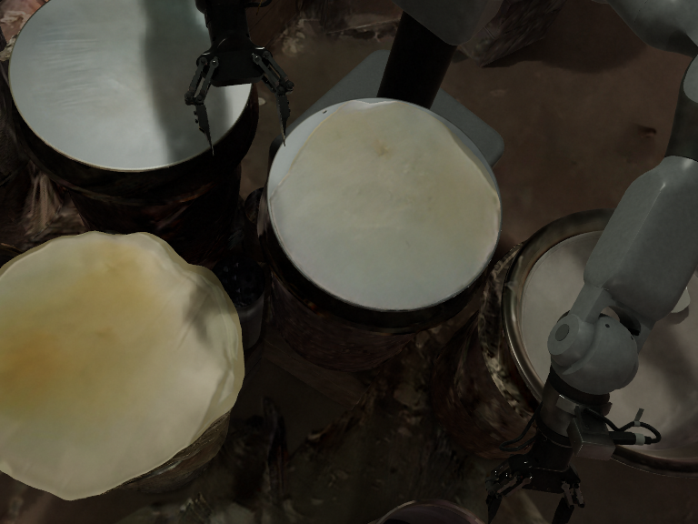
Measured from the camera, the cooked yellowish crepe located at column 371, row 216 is 112.3 cm away.
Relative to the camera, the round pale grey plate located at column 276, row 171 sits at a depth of 113.3 cm.
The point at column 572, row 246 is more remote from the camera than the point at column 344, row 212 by 24.6 cm.
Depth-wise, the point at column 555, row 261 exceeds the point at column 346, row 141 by 17.9 cm.
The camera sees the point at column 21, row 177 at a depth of 161.5 cm.
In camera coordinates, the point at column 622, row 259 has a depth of 77.2 cm.
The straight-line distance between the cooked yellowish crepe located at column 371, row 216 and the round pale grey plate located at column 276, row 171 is 17.4 cm.
